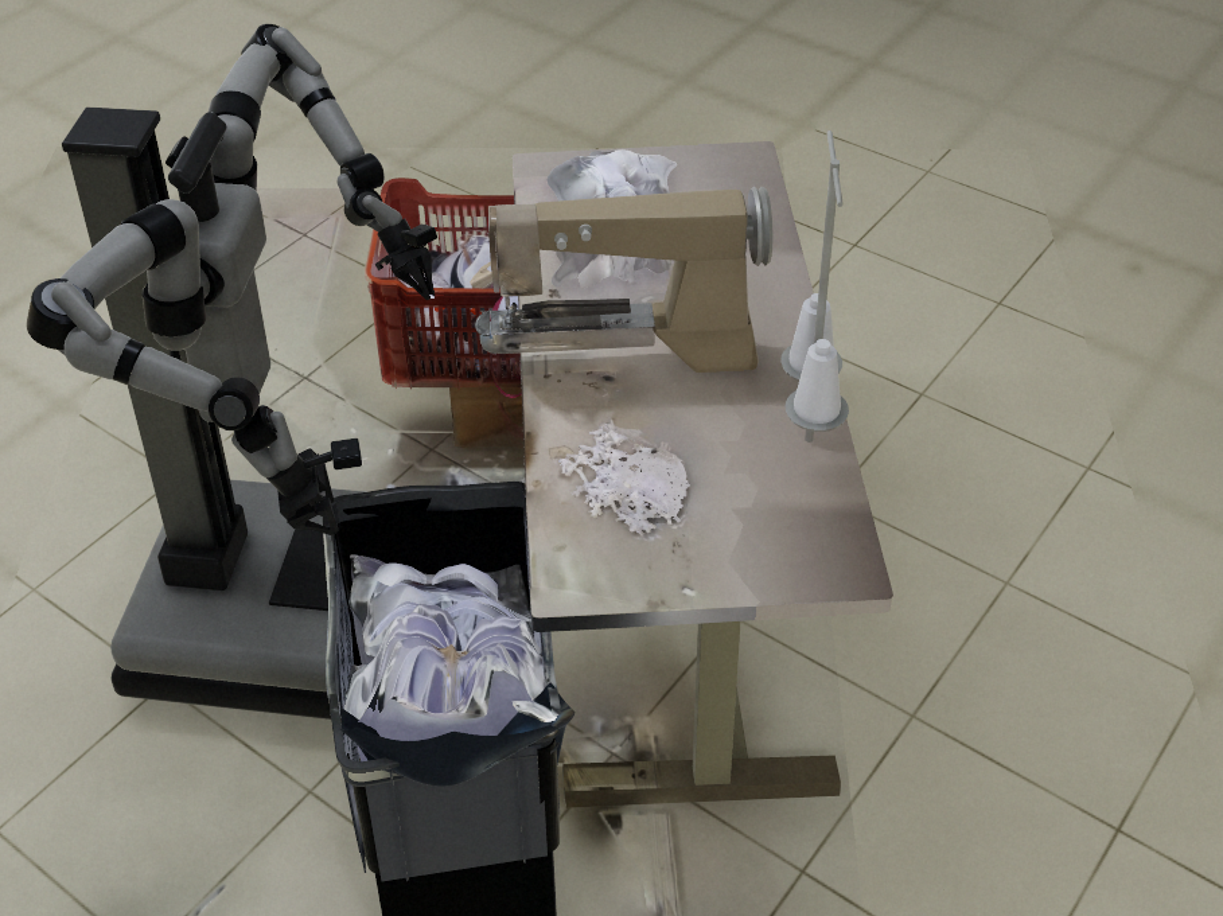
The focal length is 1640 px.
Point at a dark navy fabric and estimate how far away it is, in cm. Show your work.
Location: (466, 755)
Edge pixels: (360, 749), (563, 736)
Apparent span = √((563 − 360)² + (749 − 736)²) = 203 px
True span ≈ 29.4 cm
Distance = focal length × true span ÷ apparent span = 1640 × 29.4 ÷ 203 = 237.5 cm
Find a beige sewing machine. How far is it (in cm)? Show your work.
Location: (704, 312)
Edge pixels: (492, 279), (746, 279)
Apparent span = 746 − 492 = 254 px
True span ≈ 42.2 cm
Distance = focal length × true span ÷ apparent span = 1640 × 42.2 ÷ 254 = 272.5 cm
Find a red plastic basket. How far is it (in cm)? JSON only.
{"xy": [385, 299], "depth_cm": 336.5}
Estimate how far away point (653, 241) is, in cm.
267.4
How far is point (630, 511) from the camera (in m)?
2.581
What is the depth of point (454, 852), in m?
2.500
